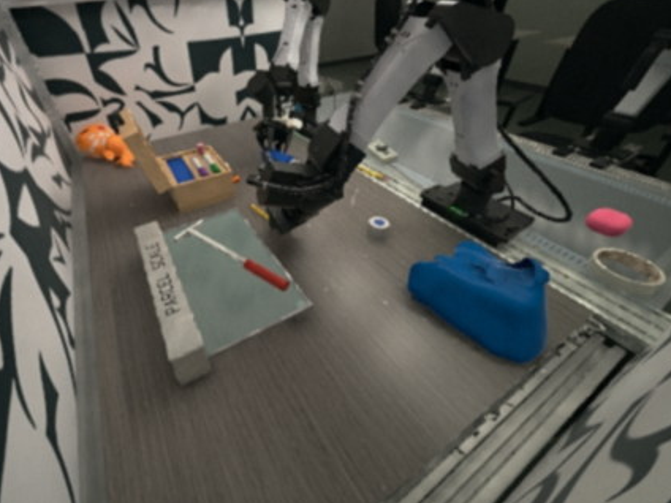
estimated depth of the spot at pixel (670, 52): 0.899 m
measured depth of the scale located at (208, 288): 0.479 m
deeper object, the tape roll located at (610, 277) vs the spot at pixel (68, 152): the spot at pixel (68, 152)
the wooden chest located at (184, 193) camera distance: 0.628 m
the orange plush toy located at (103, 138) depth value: 0.756 m
